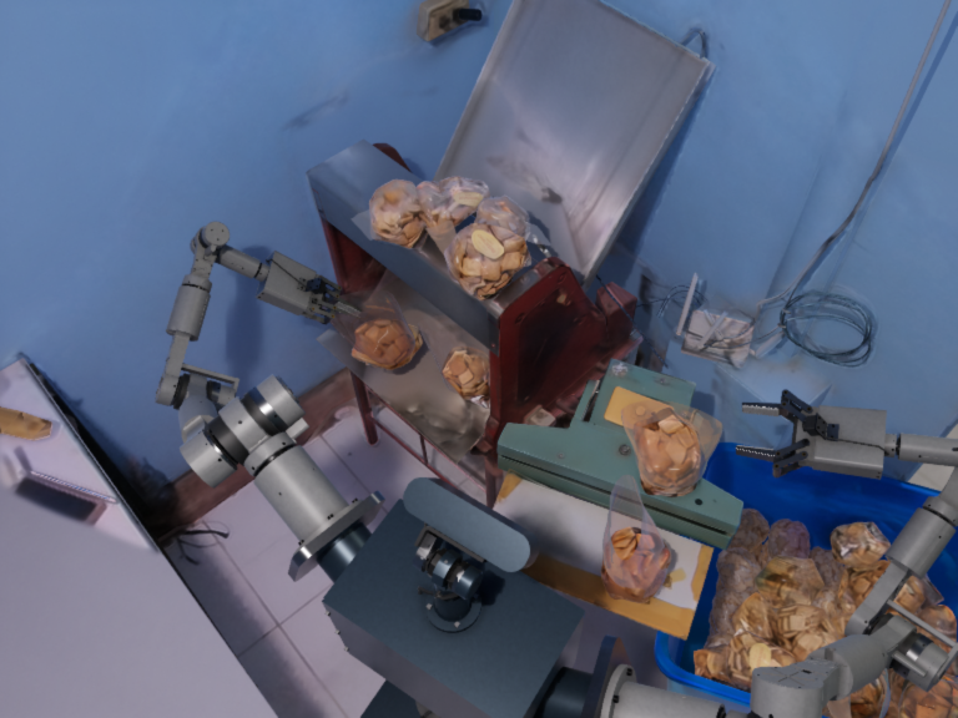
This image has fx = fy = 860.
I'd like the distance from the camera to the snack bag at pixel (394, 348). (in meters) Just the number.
1.79

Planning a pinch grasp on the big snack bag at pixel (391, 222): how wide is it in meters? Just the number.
0.13

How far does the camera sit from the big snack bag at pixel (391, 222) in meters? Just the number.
1.54

